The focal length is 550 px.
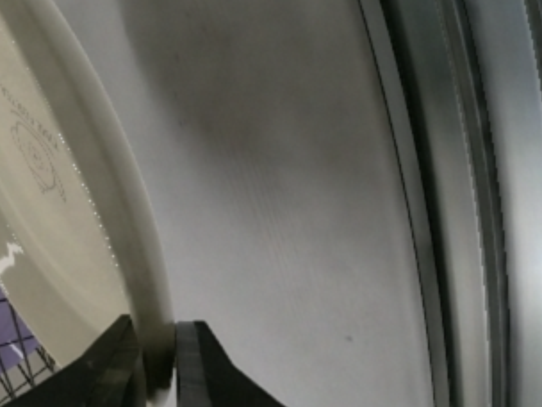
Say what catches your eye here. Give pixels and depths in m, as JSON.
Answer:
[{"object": "cream plate", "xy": [56, 225], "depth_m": 0.206}]

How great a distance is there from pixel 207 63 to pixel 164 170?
0.085m

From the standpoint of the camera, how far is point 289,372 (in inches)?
11.64

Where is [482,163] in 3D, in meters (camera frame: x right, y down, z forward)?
(0.075, -0.015, 0.186)

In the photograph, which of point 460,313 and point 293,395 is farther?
point 293,395

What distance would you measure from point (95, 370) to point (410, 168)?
13.5 cm

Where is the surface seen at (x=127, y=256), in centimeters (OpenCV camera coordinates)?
(-2.8, 1.0, 10.3)

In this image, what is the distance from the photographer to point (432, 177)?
7.64 inches

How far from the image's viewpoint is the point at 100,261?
7.31 inches

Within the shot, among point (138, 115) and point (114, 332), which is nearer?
point (114, 332)

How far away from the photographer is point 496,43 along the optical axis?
0.510 feet

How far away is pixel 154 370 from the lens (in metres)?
0.121

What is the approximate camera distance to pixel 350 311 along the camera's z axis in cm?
23.8

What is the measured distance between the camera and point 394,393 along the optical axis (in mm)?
237

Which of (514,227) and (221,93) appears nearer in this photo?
(514,227)

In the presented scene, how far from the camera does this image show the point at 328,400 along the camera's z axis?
278 millimetres

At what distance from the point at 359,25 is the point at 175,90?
0.118 meters

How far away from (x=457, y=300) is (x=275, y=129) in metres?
0.101
